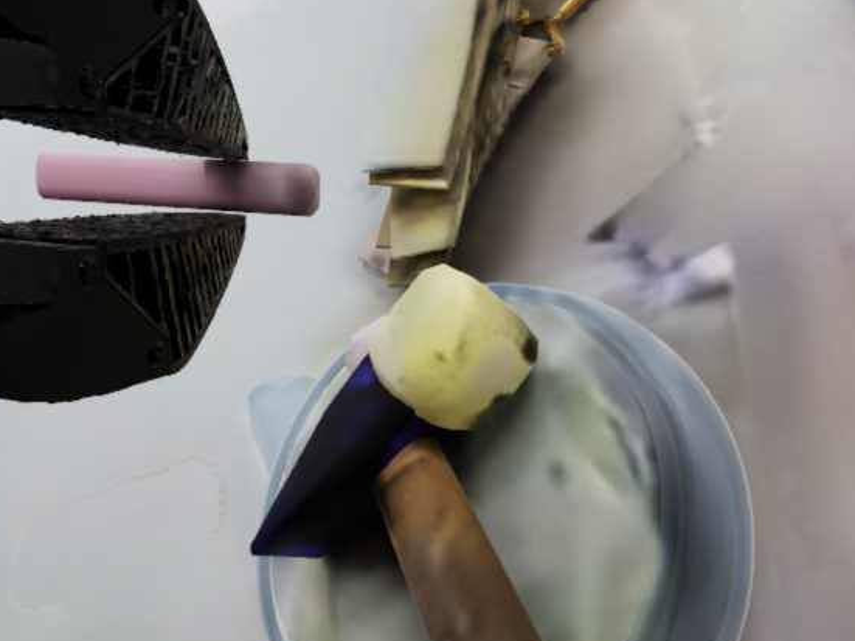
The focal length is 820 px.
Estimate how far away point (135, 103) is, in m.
0.138
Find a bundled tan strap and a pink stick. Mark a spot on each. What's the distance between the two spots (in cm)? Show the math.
Bundled tan strap: at (416, 87), depth ~ 28.3 cm
Pink stick: at (210, 185), depth ~ 19.2 cm
Difference across the image ~ 6.0 cm
Depth difference = 28.3 - 19.2 = 9.1 cm
Straight-line distance = sqrt(difference across the image**2 + depth difference**2) = sqrt(6.0**2 + 9.1**2) = 10.9 cm
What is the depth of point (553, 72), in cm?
32.2
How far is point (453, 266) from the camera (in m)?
0.311
